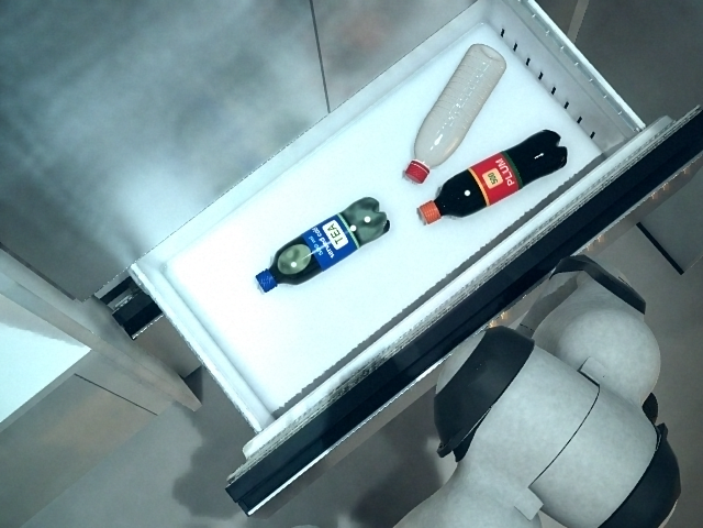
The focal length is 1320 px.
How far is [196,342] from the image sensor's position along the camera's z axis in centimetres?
176.7

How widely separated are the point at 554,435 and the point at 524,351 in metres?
0.071

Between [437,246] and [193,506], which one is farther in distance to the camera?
[193,506]

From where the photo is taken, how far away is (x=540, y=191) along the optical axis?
1.944 metres

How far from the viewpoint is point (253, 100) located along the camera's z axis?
58.92 inches

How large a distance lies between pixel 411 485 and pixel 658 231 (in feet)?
2.157

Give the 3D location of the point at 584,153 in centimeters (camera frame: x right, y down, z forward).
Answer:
(34.6, -16.4, 195.4)

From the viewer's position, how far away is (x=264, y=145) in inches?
65.27

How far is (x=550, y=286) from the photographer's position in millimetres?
1466

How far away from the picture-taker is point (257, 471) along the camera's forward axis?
1658 mm

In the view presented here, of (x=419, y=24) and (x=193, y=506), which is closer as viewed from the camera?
(x=419, y=24)

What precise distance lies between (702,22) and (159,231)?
753 mm

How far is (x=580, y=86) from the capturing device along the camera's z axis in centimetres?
187.7

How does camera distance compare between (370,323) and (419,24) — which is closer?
(419,24)

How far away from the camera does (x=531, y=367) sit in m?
1.053

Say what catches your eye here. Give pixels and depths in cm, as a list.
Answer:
- drink container [310, 257]: 187.6 cm
- dark drink bottle [544, 158]: 189.3 cm
- translucent drink bottle [462, 98]: 191.5 cm

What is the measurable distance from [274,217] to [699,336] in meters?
0.961

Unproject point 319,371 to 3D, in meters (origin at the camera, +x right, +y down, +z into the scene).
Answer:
(-0.047, 0.155, 1.902)
